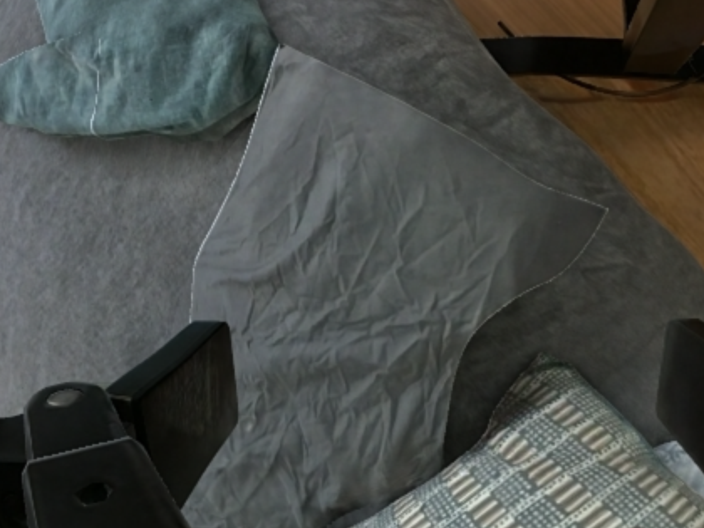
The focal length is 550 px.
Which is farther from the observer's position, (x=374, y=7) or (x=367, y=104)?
(x=374, y=7)

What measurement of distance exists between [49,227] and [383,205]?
618 mm

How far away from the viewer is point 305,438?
591 mm

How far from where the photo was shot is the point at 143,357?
801 mm

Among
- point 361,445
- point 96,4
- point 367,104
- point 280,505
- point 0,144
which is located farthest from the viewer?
point 0,144

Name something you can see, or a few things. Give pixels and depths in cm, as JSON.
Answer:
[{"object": "teal blanket", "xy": [129, 9], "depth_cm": 68.5}]

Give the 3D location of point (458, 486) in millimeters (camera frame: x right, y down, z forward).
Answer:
(101, 222, 506)

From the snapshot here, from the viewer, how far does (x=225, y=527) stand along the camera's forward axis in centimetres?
65.1

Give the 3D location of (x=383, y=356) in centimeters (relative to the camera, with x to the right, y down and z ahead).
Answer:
(3.0, 9.0, 53.2)

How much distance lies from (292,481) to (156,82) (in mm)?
530

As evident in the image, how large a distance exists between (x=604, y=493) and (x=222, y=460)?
0.432m

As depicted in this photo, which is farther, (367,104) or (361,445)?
(361,445)

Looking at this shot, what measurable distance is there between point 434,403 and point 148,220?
0.506 meters

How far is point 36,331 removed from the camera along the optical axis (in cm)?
83.3

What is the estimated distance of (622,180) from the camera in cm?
96.7

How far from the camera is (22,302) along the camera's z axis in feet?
2.750

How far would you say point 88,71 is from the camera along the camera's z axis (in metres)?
0.726

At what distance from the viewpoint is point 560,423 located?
50.5 centimetres
